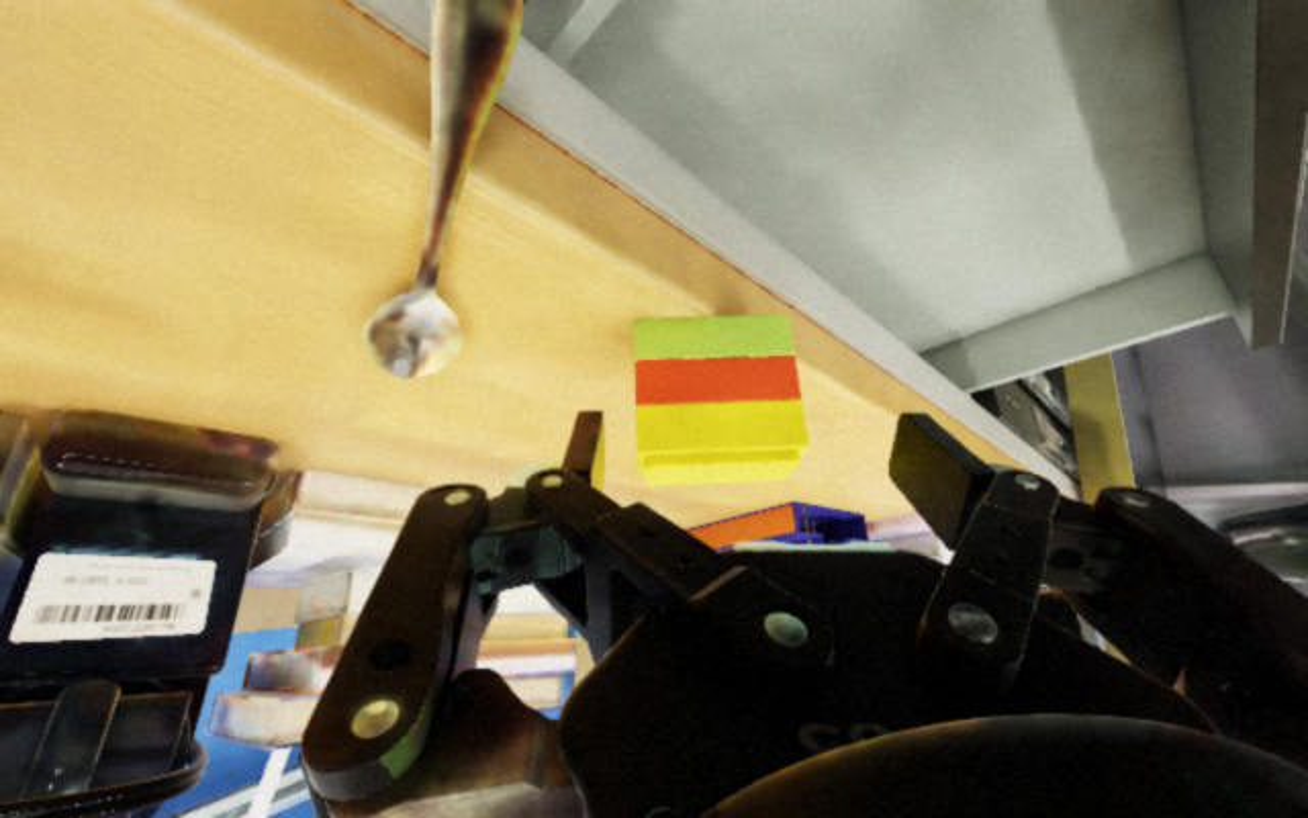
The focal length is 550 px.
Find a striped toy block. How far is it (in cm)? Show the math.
Position in the image: (775, 377)
Edge pixels: (635, 382), (799, 377)
Size in pixels = √((799 - 635)² + (382 - 377)²) = 164 px
Real size ≈ 6.4 cm
Depth = focal length · real size / size in pixels = 550 · 6.4 / 164 = 21.5 cm
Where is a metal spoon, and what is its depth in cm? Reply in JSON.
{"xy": [399, 328], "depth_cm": 21.7}
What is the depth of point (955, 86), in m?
0.30
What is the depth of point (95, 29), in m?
0.12
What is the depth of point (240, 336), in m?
0.23
